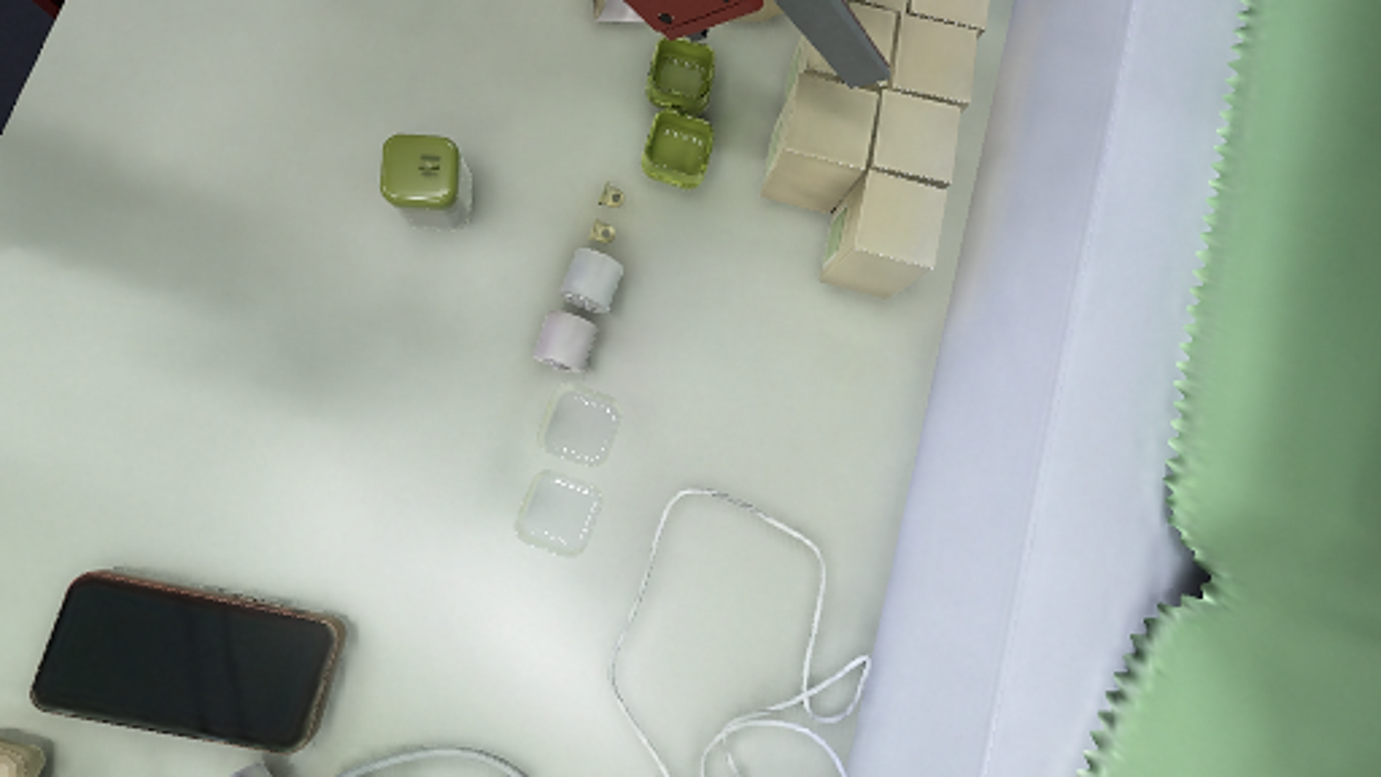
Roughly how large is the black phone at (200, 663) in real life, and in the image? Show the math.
Real size ≈ 15.0 cm
Endpoints: (48, 635), (331, 688)
Size in pixels = √((331 − 48)² + (688 − 635)²) = 288 px
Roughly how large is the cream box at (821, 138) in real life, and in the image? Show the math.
Real size ≈ 8.1 cm
Endpoints: (804, 207), (836, 81)
Size in pixels = √((836 − 804)² + (207 − 81)²) = 130 px
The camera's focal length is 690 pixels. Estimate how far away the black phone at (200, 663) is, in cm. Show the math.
Distance from the camera = focal length × real size ÷ size in pixels = 690 × 15.0 ÷ 288 = 35.9 cm
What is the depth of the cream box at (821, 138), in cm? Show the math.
Distance from the camera = focal length × real size ÷ size in pixels = 690 × 8.1 ÷ 130 = 43.0 cm
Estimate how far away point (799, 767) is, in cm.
41.4
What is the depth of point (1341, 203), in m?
0.329
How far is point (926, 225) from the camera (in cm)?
39.5
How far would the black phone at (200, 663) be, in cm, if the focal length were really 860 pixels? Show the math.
Distance from the camera = focal length × real size ÷ size in pixels = 860 × 15.0 ÷ 288 = 44.8 cm
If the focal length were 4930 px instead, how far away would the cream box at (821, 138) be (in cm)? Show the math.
Distance from the camera = focal length × real size ÷ size in pixels = 4930 × 8.1 ÷ 130 = 307.2 cm
